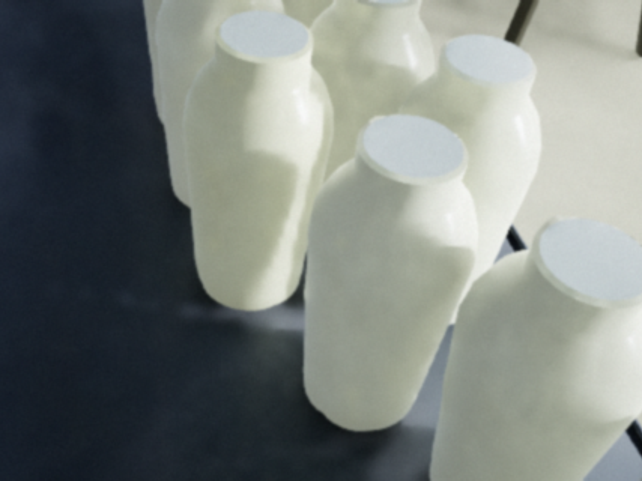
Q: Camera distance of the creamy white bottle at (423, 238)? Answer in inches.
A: 11.8
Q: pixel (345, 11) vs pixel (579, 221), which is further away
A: pixel (345, 11)
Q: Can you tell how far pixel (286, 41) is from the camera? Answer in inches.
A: 13.6
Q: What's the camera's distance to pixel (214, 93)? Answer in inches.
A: 13.7
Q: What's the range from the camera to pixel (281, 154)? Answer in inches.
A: 13.8
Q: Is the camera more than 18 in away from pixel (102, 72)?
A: Yes.
